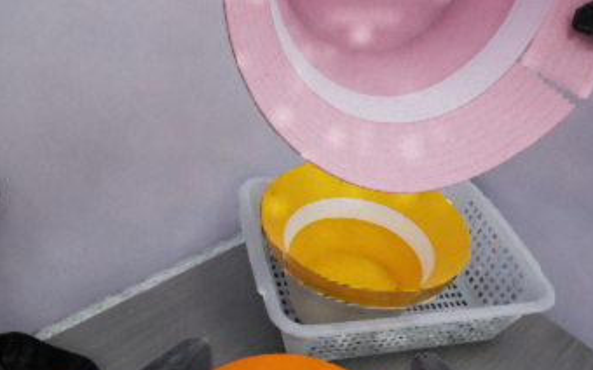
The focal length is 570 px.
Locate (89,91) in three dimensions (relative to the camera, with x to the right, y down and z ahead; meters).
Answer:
(-0.195, -0.088, 0.562)

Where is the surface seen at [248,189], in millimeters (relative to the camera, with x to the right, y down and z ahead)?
(-60, 6, 731)

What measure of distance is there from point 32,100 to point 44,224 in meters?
0.141

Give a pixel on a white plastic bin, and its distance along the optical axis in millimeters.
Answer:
(433, 318), 591 millimeters

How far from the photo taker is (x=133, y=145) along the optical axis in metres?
0.633

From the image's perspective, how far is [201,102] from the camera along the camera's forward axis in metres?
0.671

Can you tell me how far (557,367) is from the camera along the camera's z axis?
0.697m

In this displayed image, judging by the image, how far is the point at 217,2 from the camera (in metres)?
0.614

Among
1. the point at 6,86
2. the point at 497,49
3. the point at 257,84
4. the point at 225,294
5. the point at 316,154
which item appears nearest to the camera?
the point at 257,84

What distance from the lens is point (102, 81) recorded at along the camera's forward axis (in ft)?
1.856

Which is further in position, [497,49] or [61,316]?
[61,316]

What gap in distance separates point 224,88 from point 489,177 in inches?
15.71

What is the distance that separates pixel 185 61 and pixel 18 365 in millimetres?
352

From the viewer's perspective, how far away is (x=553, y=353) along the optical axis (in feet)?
2.345

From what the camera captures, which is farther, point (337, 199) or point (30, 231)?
point (337, 199)

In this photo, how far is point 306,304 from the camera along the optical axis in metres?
0.644

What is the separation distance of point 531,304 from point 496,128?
1.119 feet

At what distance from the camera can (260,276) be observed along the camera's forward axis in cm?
60.7
